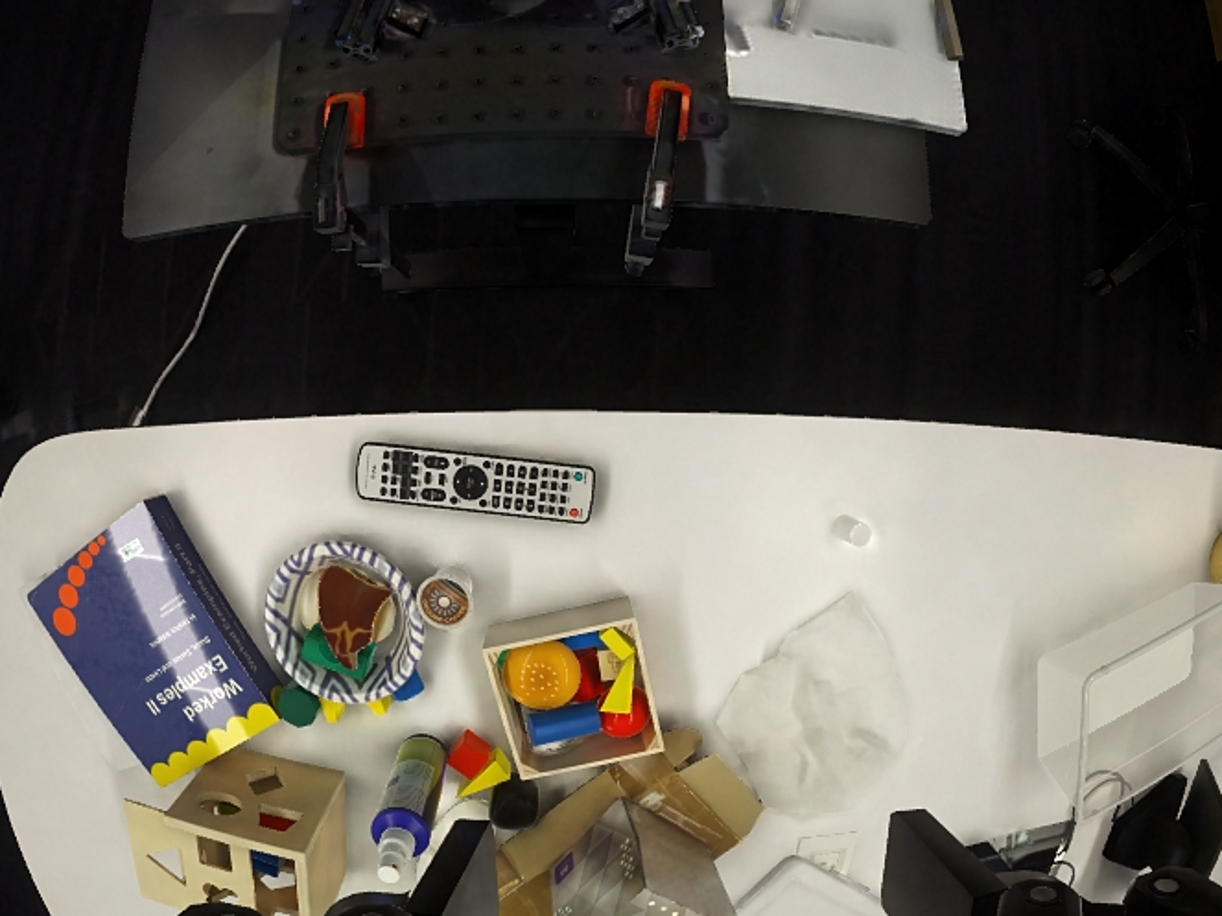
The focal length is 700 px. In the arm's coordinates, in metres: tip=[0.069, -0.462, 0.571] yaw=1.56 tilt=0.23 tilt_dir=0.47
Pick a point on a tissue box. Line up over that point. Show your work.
Tissue box: at (622, 900)
Spot straight below the gripper: (584, 491)
Offset right in the image ≈ 0.016 m
Offset up in the image ≈ -0.301 m
Image right, in the arm's axes = (cos(yaw), sin(yaw)) = (cos(1.56), sin(1.56)) = (0.011, 1.000)
Image up, in the arm's axes = (-sin(yaw), cos(yaw)) = (-1.000, 0.011)
Move = offset right * image right + offset up * image up = 0.016 * (0.011, 1.000) + (-0.301) * (-1.000, 0.011) = (0.301, 0.013) m
Target = tip + move = (0.069, -0.462) + (0.301, 0.013) = (0.370, -0.449) m
Distance to move = sqrt(0.301^2 + 0.013^2) = 0.301 m
Lined up already (within 0.02 m)? 0.301 >= 0.02, so no
